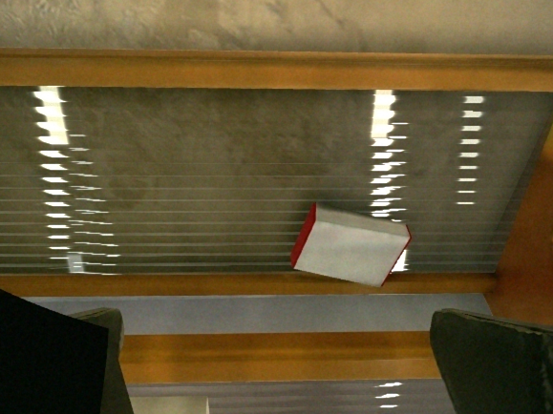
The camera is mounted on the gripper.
Prompt: How far does the camera sit from point 492,407? Tell me briefly.
Response: Roughly 9.8cm from the viewpoint.

Prompt: Tell me the distance between the camera and point 406,77. Tell me briefly.
Response: Roughly 23.5cm from the viewpoint.

Prompt: From the camera, how far is point 259,367? Answer in a sentence.
Response: Its depth is about 16.1cm.

Prompt: distance camera point 529,43
Answer in a sentence.
Response: The camera is 25.8cm from point 529,43.

Prompt: Point 546,260 closer than 40cm to the lens? Return a boolean.
Response: true

Prompt: Given point 338,263 and point 218,309, return the one closer to the camera. Tell me briefly.
Response: Should be point 338,263.

Prompt: Give an estimate of the distance between point 529,43 and point 492,407. Answer in a sentence.
Response: The distance is about 22.8cm.

Prompt: Please give distance of point 338,263 from point 546,260. Tell me briefly.
Response: About 12.9cm apart.

